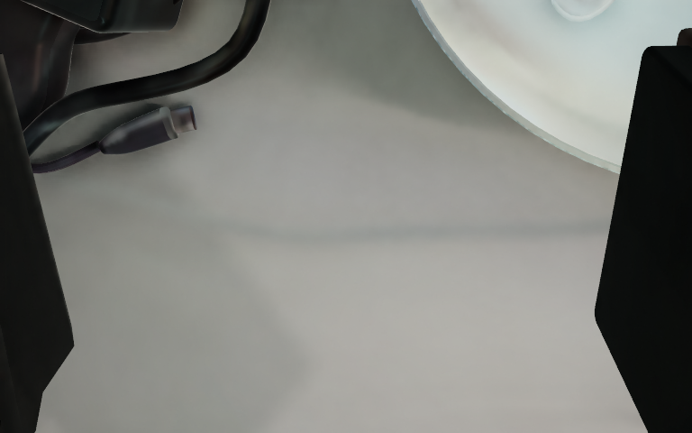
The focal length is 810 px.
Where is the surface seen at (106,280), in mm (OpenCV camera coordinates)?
(-80, 21, 271)

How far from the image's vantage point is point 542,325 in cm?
22.9

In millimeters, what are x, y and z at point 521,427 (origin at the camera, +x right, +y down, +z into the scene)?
(51, 61, 237)

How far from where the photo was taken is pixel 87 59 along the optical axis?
0.255 m

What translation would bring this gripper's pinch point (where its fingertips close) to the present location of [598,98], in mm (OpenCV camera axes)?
(53, -23, 104)

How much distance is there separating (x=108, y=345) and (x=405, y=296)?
0.352ft

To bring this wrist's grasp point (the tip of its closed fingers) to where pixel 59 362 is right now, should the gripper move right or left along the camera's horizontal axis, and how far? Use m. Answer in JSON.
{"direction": "left", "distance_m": 0.023}

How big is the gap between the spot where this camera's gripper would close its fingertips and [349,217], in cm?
17.4

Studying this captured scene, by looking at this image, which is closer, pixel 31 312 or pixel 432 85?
pixel 31 312

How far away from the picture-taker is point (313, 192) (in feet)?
0.792

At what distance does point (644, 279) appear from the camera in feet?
0.198

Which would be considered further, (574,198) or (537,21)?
(574,198)

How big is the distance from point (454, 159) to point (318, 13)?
2.21 inches

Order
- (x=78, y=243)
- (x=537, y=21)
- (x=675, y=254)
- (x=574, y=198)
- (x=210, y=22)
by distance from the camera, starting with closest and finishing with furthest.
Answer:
(x=675, y=254) → (x=537, y=21) → (x=574, y=198) → (x=210, y=22) → (x=78, y=243)

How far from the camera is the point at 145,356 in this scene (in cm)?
27.3

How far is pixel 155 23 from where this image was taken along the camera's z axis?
228 millimetres

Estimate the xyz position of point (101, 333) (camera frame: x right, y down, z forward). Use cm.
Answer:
(-8.3, 4.0, 27.7)

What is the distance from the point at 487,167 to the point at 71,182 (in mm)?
136

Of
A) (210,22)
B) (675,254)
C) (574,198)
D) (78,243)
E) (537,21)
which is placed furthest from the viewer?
(78,243)

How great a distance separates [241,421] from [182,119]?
0.100 metres

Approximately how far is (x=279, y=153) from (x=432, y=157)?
0.046 meters

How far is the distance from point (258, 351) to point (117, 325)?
0.051 metres

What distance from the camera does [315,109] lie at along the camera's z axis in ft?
0.772

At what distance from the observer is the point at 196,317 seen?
26.4 cm

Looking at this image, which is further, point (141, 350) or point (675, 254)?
point (141, 350)

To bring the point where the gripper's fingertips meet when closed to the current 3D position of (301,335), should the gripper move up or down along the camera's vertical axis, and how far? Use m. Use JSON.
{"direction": "down", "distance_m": 0.038}

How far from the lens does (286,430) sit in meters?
0.263
